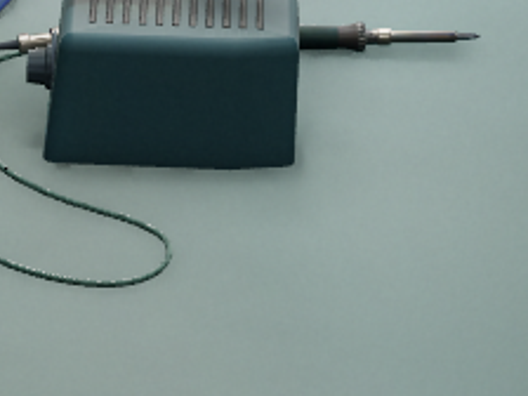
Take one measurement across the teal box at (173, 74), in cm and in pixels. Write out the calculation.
Actual span ≈ 18.2 cm
Endpoints: (26, 69), (298, 79)
Span in the image = √((298 − 26)² + (79 − 69)²) = 272 px
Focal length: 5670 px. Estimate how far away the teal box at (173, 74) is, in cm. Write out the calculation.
Distance from the camera = focal length × actual span ÷ span in the image = 5670 × 18.2 ÷ 272 = 379.4 cm
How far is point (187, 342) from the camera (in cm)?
346.9
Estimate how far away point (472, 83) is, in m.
3.90
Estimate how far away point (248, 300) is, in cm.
353.3
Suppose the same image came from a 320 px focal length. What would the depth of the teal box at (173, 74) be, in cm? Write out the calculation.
Distance from the camera = focal length × actual span ÷ span in the image = 320 × 18.2 ÷ 272 = 21.4 cm
